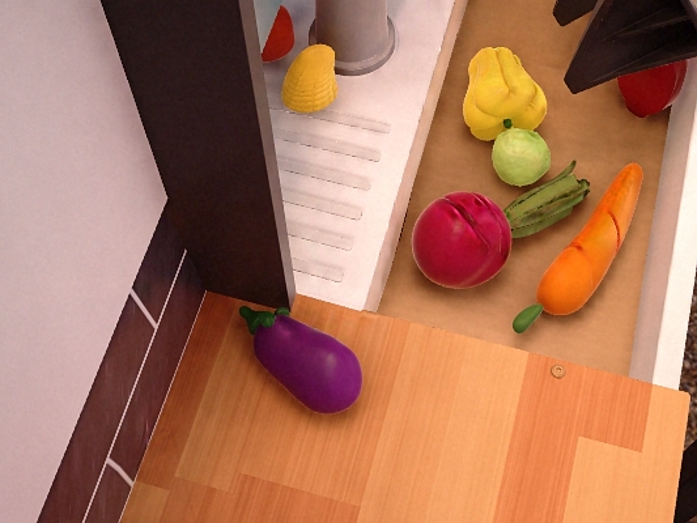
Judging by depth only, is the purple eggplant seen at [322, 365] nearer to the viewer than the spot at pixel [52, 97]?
No

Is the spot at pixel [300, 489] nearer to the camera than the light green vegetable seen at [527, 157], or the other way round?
The spot at pixel [300, 489]

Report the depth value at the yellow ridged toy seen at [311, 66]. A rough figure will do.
About 54 centimeters

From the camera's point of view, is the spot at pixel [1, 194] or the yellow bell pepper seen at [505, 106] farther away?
The yellow bell pepper seen at [505, 106]

